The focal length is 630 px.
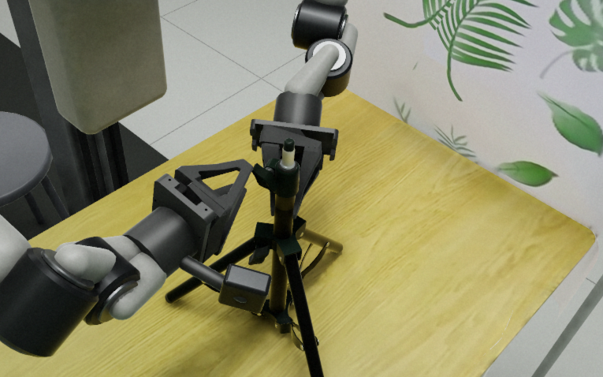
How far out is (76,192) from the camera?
1262 millimetres

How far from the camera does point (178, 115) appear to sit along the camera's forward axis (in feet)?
7.530

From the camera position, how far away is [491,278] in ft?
3.144

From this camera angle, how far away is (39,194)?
1987 mm

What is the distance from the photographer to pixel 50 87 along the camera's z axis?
1.068m

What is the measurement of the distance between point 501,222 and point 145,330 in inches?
23.01

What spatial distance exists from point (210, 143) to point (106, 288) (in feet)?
2.126

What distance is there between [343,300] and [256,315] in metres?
0.128

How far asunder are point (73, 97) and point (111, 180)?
33.8cm

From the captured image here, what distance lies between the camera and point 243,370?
82.8 centimetres

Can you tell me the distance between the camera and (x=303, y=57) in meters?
2.600

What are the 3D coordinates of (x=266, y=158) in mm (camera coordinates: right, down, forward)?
(-39, -33, 716)

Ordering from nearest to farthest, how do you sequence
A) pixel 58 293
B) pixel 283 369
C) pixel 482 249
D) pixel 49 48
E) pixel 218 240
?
pixel 58 293 → pixel 218 240 → pixel 283 369 → pixel 49 48 → pixel 482 249

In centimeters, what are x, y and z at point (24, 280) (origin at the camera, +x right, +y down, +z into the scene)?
(-19.3, 6.4, 44.1)

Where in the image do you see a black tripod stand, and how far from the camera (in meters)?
(276,240), 0.751 meters

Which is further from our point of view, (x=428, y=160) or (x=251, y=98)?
(x=251, y=98)

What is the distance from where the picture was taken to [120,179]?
1276mm

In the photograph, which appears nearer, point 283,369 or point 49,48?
point 283,369
